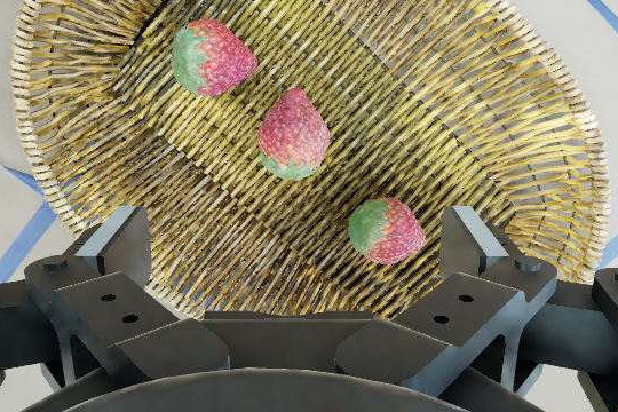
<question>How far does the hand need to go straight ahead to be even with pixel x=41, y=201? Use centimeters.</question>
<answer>about 13.1 cm</answer>
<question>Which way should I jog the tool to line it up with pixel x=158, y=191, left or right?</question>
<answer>left</answer>
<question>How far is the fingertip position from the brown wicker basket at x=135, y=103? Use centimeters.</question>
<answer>about 14.0 cm</answer>
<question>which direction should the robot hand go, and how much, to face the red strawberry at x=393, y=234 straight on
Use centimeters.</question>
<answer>right: 4.2 cm, then down: 3.7 cm</answer>
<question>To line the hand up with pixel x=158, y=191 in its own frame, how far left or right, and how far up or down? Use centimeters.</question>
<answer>left: 6.9 cm, then down: 2.4 cm</answer>
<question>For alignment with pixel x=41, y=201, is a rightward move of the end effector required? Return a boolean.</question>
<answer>false</answer>
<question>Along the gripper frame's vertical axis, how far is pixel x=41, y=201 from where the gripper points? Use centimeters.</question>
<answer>down: 3.6 cm</answer>
